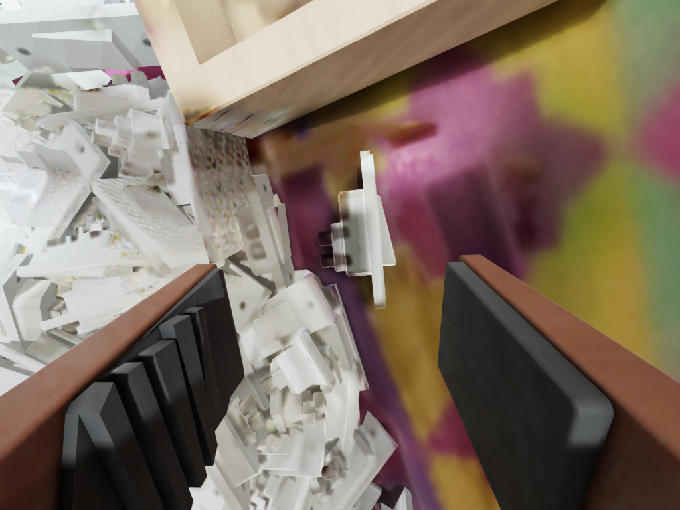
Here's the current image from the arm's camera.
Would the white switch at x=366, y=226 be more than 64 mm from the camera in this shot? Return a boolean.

true

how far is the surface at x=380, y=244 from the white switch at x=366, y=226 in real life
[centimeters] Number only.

0.8

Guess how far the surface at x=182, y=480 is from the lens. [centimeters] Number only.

4.0

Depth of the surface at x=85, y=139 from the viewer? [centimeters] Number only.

11.7

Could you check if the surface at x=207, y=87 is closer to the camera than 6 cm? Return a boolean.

false

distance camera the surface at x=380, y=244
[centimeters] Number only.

10.4

